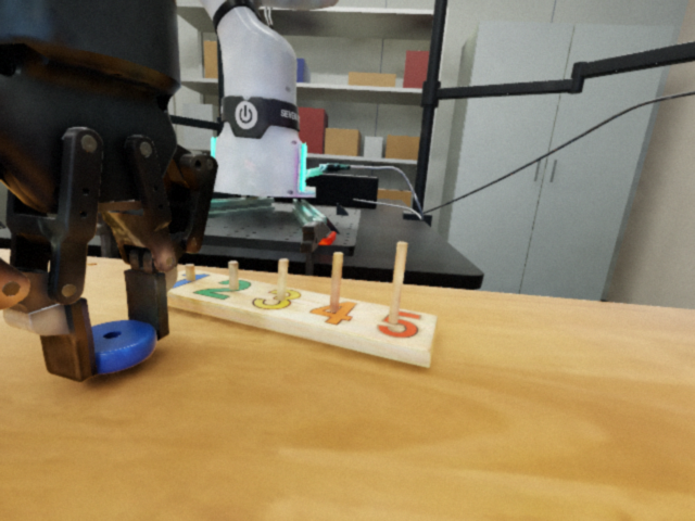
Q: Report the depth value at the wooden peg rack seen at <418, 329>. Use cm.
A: 21.1 cm
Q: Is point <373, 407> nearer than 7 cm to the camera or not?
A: no
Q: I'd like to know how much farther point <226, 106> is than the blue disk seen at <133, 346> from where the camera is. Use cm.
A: 33.7 cm
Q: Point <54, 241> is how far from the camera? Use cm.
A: 12.8 cm
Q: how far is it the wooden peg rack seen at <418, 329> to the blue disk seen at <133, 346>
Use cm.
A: 15.5 cm
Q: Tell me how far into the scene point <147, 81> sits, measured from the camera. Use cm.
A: 13.4 cm
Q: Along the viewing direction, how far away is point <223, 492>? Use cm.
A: 11.0 cm
